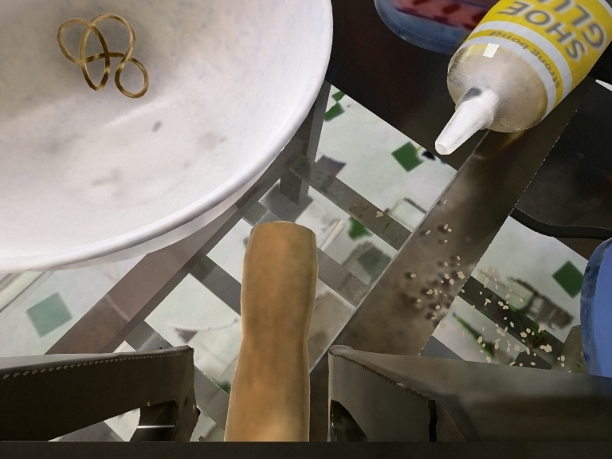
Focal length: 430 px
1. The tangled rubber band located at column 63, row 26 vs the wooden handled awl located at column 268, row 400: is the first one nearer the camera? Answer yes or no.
no
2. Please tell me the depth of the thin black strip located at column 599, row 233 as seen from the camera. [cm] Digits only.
14.9
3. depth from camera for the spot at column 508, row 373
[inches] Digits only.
1.4
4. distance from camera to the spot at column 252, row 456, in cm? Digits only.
1.6
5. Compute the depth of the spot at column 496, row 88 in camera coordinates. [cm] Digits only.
13.4
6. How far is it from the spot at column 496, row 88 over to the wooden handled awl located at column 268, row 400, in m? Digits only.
0.113
